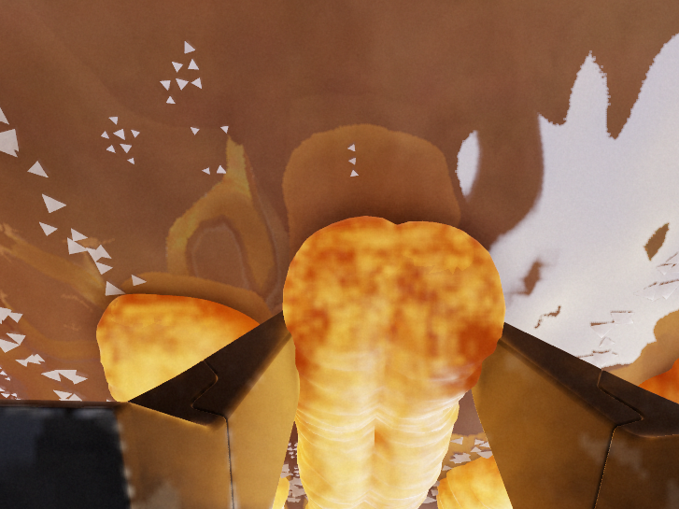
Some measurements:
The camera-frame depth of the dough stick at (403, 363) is 9cm.
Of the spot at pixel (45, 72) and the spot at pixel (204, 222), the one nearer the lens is the spot at pixel (45, 72).
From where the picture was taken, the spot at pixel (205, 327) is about 12cm away.
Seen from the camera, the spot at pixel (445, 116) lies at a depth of 9cm.
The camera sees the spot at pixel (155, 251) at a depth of 11cm.
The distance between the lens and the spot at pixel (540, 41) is 8cm.
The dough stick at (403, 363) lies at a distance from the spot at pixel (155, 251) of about 6cm.
